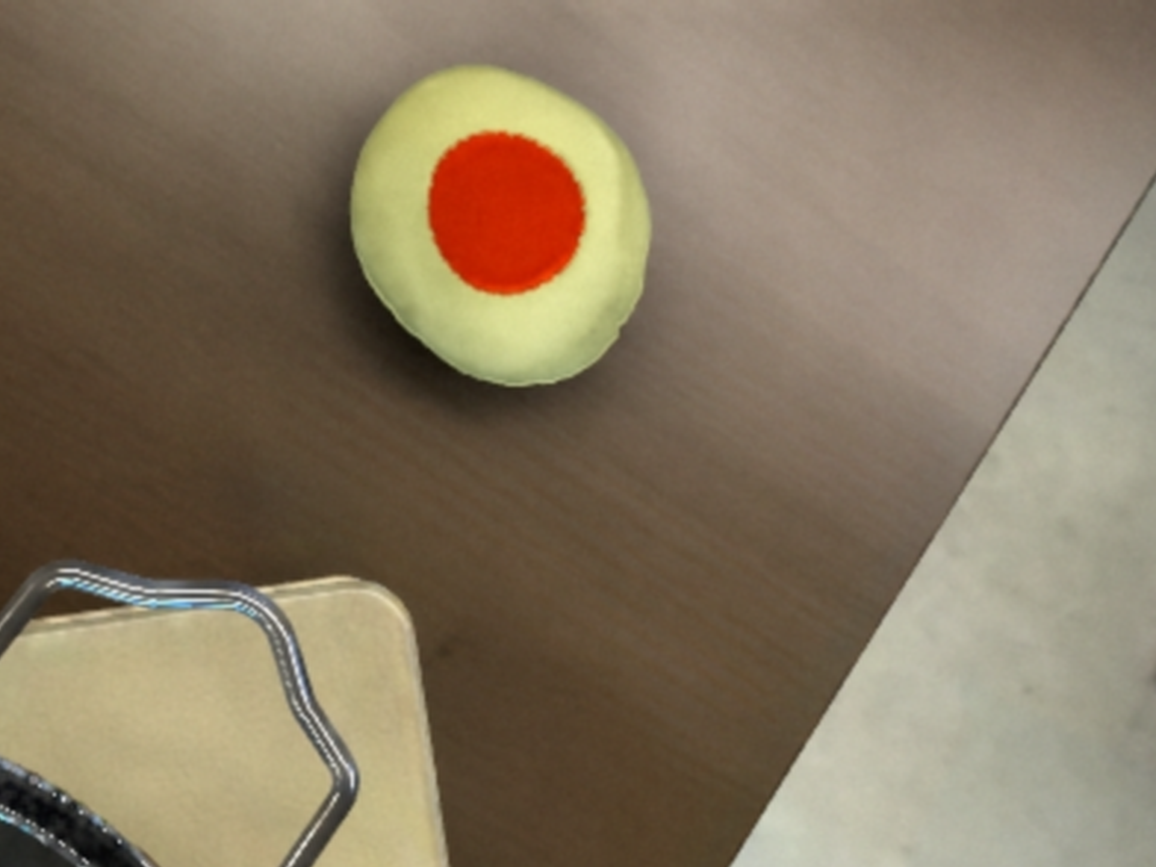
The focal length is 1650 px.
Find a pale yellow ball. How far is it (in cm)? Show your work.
Location: (517, 266)
Edges: (389, 109), (619, 339)
Span in pixels = √((619 - 389)² + (339 - 109)²) = 325 px
True span ≈ 5.7 cm
Distance from the camera = focal length · true span / span in pixels = 1650 · 5.7 / 325 = 28.9 cm
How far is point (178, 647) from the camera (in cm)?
20.5
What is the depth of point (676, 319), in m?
0.31
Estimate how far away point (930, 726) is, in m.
1.04
